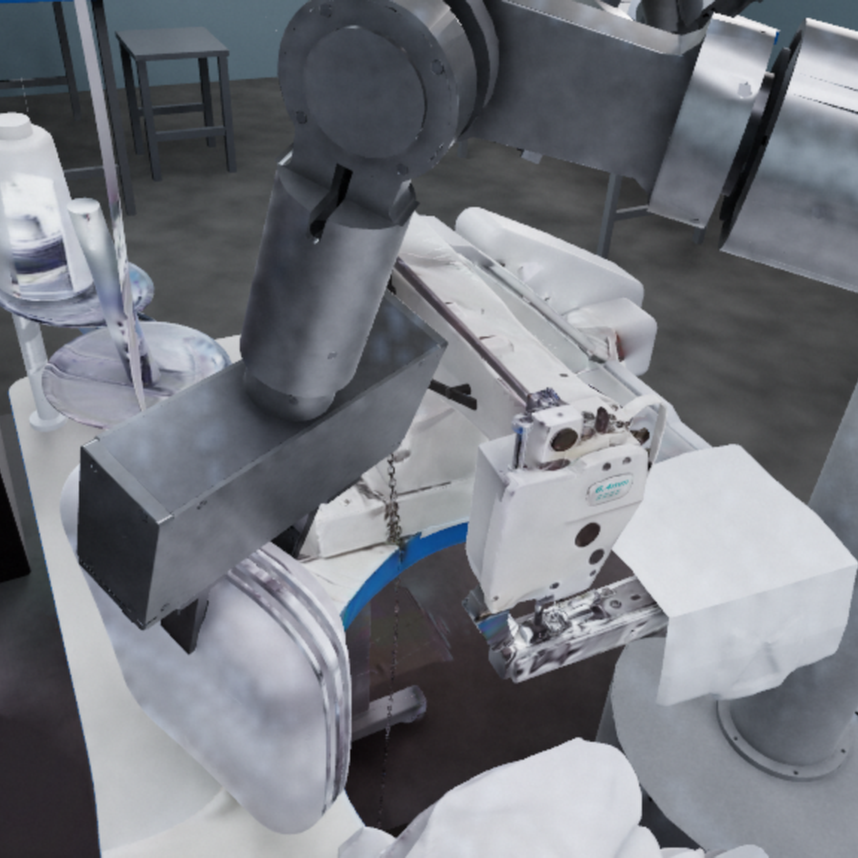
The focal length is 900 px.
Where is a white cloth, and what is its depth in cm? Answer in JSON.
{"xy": [729, 614], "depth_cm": 81.7}
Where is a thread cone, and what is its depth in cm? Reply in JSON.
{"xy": [20, 157], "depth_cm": 61.7}
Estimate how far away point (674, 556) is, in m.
0.846
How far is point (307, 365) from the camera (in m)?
0.329
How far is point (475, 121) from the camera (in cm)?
29.8
